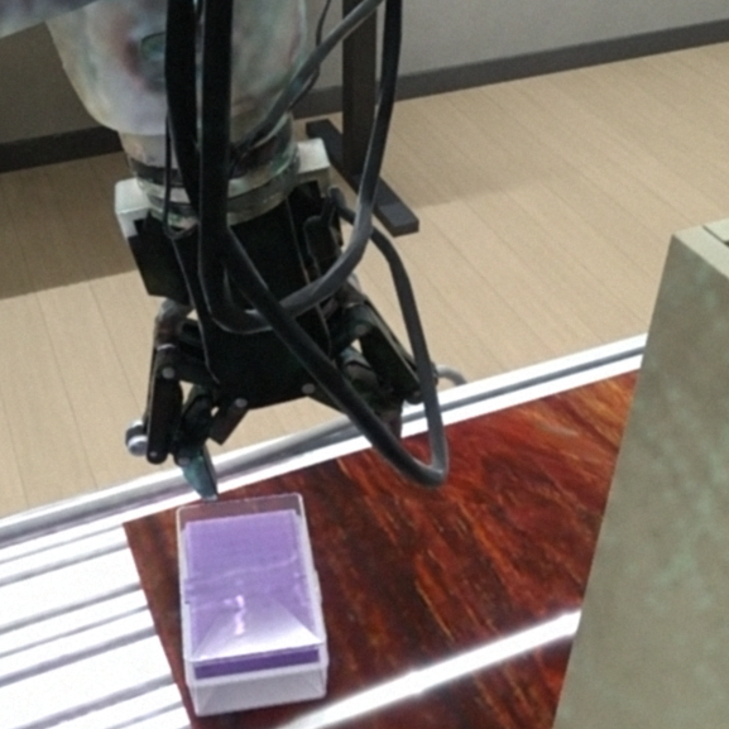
Operator: Need depth of the purple pipette tip box near column 272, row 618 from the camera.
Robot: 60.0 centimeters from the camera.
Operator: Is the spot at pixel column 575, row 461 more in the foreground than the spot at pixel column 115, row 292? (yes/no)
Robot: Yes
Operator: Does the spot at pixel column 628, row 425 or the spot at pixel column 182, row 379 sit farther from the camera?
Robot: The spot at pixel column 182, row 379 is farther.
Operator: What distance is there between the spot at pixel column 475, row 238 and the purple pipette tip box near column 272, row 618?
Robot: Estimated: 192.4 centimeters.
Operator: Given 100 centimeters, is the spot at pixel column 475, row 238 nearer the camera than that? (yes/no)
Robot: No
Operator: how far is the spot at pixel column 480, row 714 from the spot at pixel column 115, row 292 in real life
Robot: Around 178.5 centimeters, point to point.
Operator: please estimate depth for the spot at pixel column 480, row 714
Robot: Around 62.0 centimeters.
